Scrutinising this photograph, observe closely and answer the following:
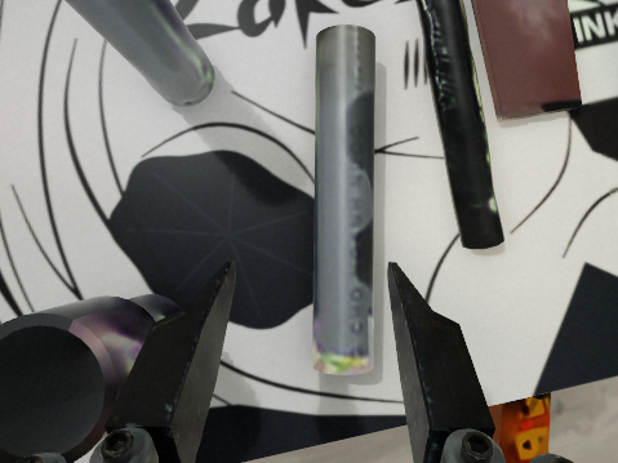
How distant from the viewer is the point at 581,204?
0.198 m

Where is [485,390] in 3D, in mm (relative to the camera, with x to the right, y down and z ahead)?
(80, 71, 199)

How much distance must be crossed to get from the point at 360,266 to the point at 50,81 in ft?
0.550

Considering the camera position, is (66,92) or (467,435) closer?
(467,435)

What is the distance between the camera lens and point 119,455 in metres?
0.074

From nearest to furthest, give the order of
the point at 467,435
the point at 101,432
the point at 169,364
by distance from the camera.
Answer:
the point at 467,435
the point at 169,364
the point at 101,432

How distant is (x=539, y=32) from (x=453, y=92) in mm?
50

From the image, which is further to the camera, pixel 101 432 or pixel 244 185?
pixel 244 185

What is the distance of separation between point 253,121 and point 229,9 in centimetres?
5.5

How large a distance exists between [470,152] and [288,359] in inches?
4.85

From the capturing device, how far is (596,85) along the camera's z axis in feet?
0.654

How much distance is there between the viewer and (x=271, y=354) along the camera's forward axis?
20.3 cm

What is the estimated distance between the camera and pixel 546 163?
19.9 centimetres

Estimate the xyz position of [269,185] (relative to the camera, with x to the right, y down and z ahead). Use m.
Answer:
(-0.018, -0.022, 0.205)

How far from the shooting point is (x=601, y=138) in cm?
19.8

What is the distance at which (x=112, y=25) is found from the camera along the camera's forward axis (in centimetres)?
13.6

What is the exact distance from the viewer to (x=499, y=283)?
0.199 meters

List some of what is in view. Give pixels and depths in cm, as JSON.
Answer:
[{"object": "black wrapped rod", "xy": [435, 23], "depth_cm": 19.5}, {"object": "long maroon slab", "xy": [527, 79], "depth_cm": 19.4}]
